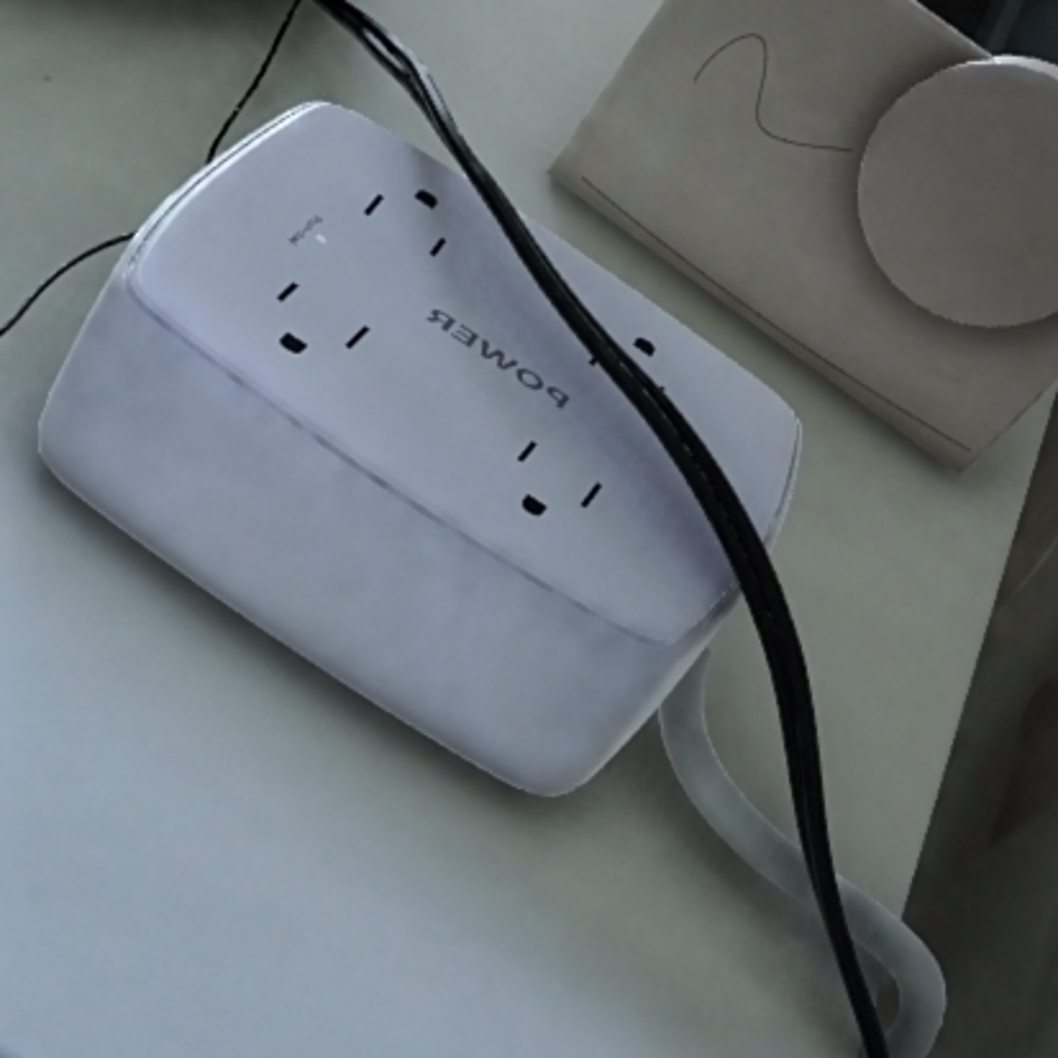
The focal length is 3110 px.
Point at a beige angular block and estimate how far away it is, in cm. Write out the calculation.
Pixel: (1025, 188)
Endpoints: (760, 327), (969, 40)
Size in pixels = sqrt((969 - 760)^2 + (327 - 40)^2) = 355 px
Physical size ≈ 7.1 cm
Depth = focal length * physical size / size in pixels = 3110 * 7.1 / 355 = 62.2 cm
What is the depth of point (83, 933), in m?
0.426
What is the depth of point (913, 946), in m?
0.487
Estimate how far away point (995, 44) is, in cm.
242.4
